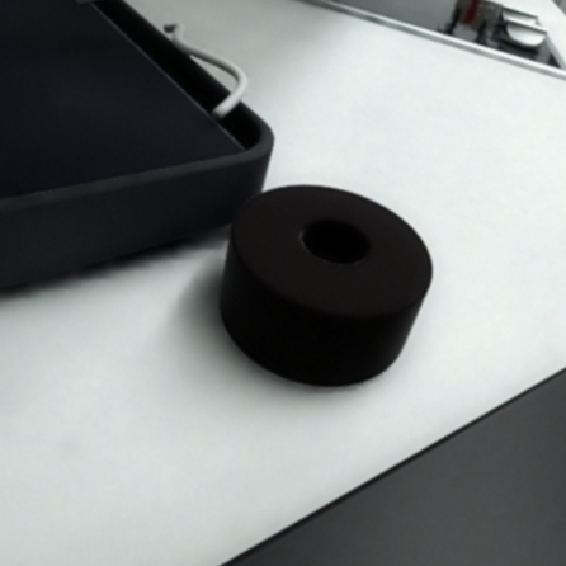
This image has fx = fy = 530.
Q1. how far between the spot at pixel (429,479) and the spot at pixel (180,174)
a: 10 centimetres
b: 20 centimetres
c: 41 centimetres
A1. a

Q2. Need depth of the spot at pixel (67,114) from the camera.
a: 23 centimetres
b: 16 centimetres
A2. b

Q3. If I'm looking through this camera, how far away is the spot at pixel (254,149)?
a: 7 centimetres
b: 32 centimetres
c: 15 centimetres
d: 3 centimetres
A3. c

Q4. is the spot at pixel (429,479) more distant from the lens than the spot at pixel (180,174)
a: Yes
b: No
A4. b

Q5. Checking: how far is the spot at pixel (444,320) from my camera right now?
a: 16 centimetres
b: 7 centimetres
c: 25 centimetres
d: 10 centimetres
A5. a

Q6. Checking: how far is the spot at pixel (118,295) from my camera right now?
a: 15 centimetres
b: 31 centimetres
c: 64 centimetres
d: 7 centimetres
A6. a

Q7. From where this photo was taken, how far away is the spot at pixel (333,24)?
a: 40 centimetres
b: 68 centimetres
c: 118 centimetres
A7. a

